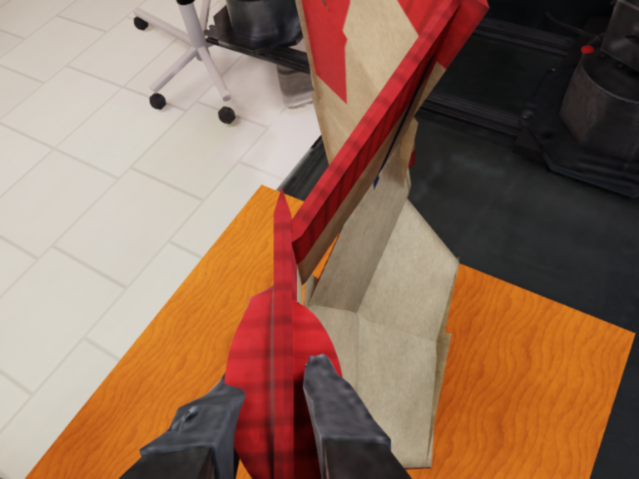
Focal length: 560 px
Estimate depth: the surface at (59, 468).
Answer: About 416 mm.
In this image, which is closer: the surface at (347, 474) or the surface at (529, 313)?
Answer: It's the surface at (347, 474).
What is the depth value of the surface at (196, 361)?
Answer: It's about 453 mm away.
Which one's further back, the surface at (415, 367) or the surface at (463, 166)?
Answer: I think the surface at (463, 166).
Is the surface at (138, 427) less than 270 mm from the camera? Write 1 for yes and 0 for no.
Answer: 0
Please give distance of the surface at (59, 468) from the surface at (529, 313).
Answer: Estimated: 378 mm.
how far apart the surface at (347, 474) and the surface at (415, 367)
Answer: approx 242 mm
